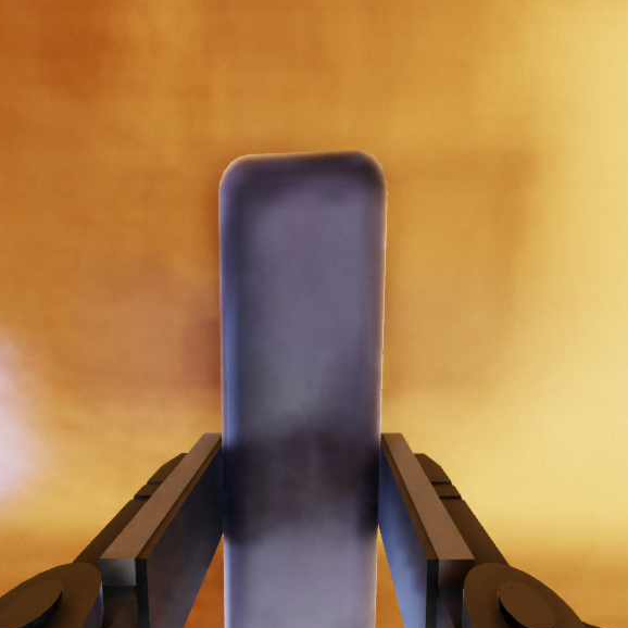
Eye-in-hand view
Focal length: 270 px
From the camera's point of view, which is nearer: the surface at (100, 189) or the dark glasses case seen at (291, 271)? the dark glasses case seen at (291, 271)
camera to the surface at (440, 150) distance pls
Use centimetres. approx. 9.0 cm
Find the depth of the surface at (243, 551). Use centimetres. approx. 6.2 cm
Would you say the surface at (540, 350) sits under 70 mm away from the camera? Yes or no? no
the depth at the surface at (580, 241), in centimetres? approx. 9.1 cm
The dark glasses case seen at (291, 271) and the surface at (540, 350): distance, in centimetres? approx. 9.6 cm
